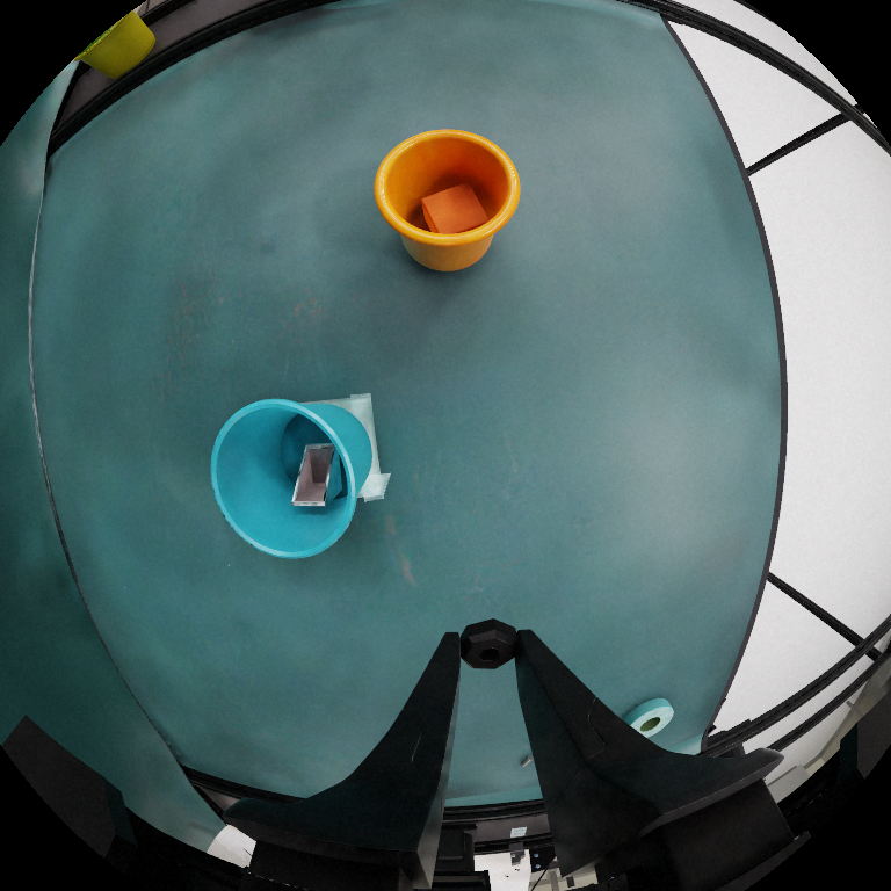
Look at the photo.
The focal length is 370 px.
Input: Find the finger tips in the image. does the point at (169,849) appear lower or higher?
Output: Lower
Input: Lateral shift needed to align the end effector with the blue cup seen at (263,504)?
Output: 10.2cm left
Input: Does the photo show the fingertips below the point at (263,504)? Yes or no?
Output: Yes
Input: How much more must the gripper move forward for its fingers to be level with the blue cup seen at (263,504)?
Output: 7.4cm
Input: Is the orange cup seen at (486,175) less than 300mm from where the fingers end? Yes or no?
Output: Yes
